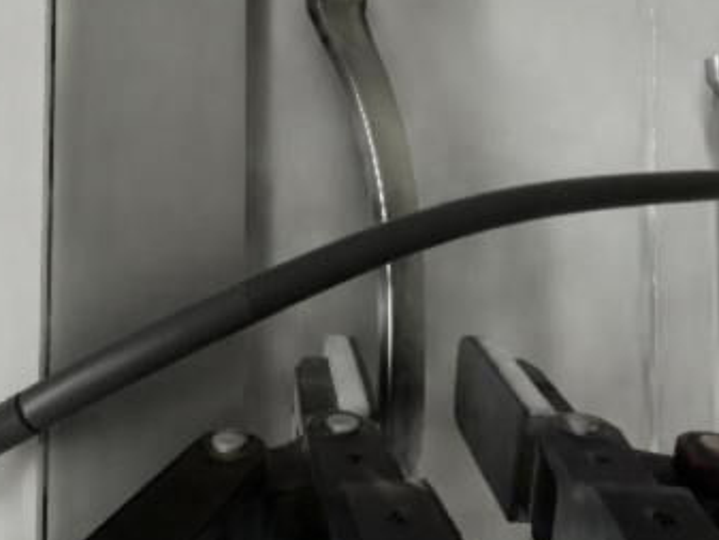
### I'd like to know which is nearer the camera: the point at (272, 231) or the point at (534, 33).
point at (272, 231)

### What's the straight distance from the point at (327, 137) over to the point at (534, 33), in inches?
3.7

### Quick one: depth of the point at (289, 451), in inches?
4.9

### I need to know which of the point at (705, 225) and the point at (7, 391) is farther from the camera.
point at (705, 225)

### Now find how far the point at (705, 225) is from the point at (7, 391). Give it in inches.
10.7

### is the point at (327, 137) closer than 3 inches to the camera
nope

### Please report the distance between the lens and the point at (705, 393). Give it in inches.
12.5

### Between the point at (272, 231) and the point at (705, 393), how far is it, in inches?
8.3

